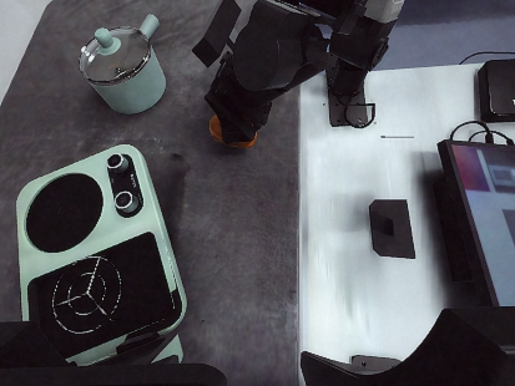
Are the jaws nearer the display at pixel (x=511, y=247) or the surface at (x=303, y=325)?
surface at (x=303, y=325)
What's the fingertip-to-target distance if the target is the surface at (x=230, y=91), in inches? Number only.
12.3
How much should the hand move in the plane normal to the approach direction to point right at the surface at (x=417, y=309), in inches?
right 10.7, down 4.5
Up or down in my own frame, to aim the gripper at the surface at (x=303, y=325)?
down
